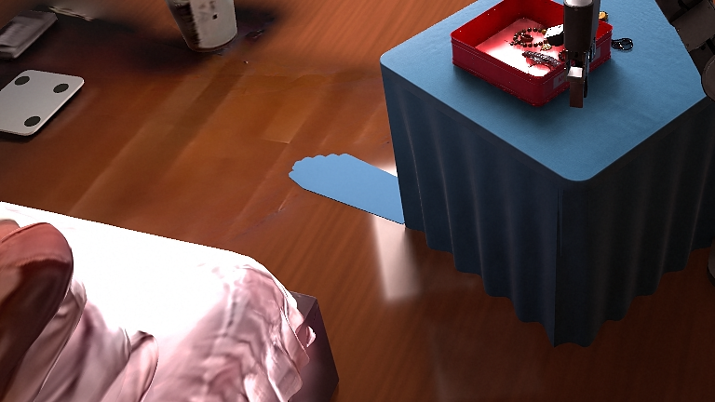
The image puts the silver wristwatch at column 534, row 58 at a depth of one hundred seventy-five centimetres.
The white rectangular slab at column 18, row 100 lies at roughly two hundred eighty-seven centimetres from the camera.
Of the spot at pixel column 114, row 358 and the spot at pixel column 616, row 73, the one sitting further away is the spot at pixel column 616, row 73.
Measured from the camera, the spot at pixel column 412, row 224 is two hundred eighteen centimetres away.
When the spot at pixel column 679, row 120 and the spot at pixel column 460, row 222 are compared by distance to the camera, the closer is the spot at pixel column 679, row 120.
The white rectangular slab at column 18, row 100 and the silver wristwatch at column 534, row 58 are one hundred eighty-nine centimetres apart.
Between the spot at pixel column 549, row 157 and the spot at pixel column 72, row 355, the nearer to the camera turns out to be the spot at pixel column 72, row 355.
